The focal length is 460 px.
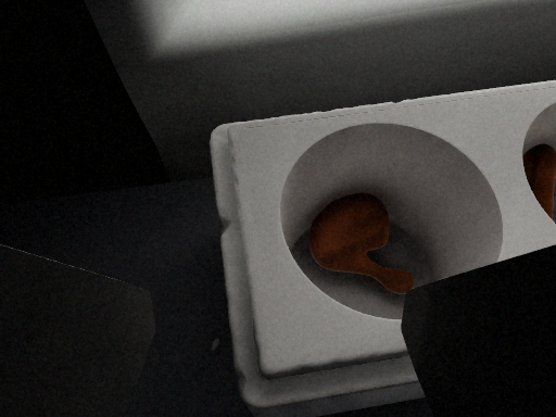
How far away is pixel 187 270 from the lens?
1.087 ft

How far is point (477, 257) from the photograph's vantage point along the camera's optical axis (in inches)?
8.99

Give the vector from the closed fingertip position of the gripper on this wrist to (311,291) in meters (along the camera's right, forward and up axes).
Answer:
(0.014, 0.082, -0.011)

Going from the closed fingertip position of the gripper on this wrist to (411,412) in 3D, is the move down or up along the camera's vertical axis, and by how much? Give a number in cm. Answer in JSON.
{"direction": "down", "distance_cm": 10.3}

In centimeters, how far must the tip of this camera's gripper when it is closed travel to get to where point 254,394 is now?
9.1

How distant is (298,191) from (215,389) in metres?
0.141

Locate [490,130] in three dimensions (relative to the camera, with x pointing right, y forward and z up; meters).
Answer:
(0.105, 0.229, 0.038)

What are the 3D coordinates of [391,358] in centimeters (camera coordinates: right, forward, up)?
(4.6, 18.9, -6.1)

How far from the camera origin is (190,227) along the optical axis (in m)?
0.347

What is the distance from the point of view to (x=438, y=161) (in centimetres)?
24.0

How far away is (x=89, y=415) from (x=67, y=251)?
291 mm

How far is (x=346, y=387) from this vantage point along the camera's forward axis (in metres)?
0.186

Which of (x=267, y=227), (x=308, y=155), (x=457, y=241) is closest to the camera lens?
(x=267, y=227)

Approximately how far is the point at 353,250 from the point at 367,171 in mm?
49

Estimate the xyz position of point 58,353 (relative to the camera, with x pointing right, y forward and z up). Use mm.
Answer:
(-31, 65, -20)

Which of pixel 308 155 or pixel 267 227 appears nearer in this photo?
pixel 267 227

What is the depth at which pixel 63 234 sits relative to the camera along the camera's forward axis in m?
0.345

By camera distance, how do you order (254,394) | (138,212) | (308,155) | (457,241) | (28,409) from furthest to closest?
(138,212) > (457,241) > (308,155) > (254,394) > (28,409)

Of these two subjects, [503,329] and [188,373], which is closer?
[503,329]

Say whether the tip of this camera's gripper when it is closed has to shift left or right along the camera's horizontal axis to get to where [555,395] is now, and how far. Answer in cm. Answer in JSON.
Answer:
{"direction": "right", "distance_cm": 3.2}

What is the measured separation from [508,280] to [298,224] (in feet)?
0.737

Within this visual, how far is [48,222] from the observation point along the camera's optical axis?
35.0 centimetres

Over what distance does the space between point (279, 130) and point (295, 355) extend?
0.108m

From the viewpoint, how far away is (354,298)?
0.962 feet

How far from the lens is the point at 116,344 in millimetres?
86

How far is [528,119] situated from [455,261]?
0.083 meters

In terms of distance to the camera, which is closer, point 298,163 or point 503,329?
point 503,329
